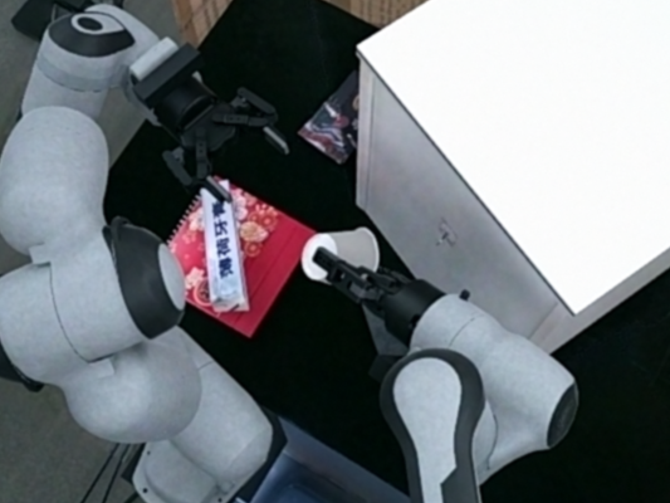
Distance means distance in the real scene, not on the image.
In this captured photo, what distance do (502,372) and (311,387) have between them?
63.4cm

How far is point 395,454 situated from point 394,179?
463mm

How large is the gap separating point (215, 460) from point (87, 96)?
472 mm

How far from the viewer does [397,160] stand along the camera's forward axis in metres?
1.319

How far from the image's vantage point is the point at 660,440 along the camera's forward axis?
1590mm

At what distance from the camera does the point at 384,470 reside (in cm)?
157.6

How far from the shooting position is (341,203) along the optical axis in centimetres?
171.0

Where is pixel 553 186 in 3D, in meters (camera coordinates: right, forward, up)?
(0.243, 1.115, 0.073)

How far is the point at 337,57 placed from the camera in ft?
5.889

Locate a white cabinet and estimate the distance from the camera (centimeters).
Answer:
[497,111], 114.2 centimeters

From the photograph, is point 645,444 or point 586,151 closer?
point 586,151

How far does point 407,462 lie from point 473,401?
83mm

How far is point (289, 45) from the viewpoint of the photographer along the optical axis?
1803mm

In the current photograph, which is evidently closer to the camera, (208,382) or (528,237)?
(528,237)

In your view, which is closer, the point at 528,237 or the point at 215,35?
the point at 528,237

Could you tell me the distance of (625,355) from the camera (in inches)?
64.17

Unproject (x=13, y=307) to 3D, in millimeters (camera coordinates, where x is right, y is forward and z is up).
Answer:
(-303, 921, -53)

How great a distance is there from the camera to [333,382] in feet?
5.306
